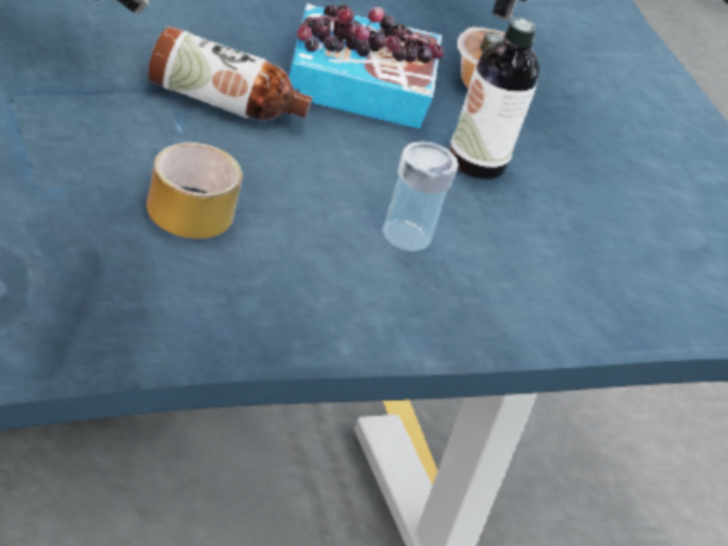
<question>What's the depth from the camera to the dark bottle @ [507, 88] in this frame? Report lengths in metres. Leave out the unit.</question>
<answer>1.78</answer>
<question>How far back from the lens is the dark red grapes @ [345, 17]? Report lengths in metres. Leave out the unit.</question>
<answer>1.88</answer>
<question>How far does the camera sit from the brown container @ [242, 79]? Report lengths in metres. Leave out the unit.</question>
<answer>1.81</answer>
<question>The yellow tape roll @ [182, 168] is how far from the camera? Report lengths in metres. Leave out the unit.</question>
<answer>1.71</answer>
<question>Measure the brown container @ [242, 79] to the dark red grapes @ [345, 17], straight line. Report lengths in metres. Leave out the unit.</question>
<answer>0.16</answer>
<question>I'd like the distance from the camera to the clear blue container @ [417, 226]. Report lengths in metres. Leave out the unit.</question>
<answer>1.71</answer>
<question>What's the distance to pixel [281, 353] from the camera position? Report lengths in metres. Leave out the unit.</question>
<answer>1.57</answer>
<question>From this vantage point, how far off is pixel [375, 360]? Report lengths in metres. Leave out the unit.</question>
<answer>1.59</answer>
